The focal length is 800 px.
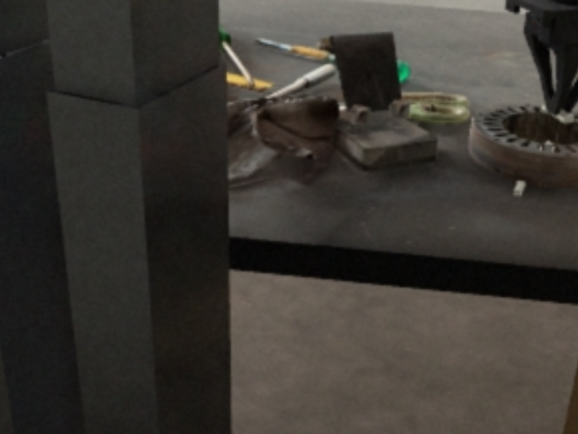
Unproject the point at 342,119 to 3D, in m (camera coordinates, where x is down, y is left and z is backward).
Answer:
(-0.088, -0.049, -0.717)

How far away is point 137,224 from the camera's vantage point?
361 millimetres

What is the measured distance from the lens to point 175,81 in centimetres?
36.1

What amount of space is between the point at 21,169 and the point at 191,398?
14.9cm

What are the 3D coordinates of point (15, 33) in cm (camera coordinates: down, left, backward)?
(-8.9, 13.2, -39.9)

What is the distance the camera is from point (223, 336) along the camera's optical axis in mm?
462

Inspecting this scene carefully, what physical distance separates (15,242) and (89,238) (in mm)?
72

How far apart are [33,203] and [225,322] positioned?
0.121m

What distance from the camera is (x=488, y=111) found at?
2.370ft

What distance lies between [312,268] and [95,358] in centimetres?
20.0

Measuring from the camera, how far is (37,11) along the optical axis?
0.409m

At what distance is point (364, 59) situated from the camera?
0.694m

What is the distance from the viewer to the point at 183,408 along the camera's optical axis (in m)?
0.435

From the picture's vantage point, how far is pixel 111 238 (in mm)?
371

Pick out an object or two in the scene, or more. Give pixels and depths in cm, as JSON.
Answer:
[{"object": "green handled scissors", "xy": [426, 103], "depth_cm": 79.1}, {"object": "dark metal stand", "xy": [362, 69], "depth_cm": 69.3}, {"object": "brown rag", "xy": [298, 135], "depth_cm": 67.6}, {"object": "grey slotted metal ring", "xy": [494, 149], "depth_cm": 65.8}]
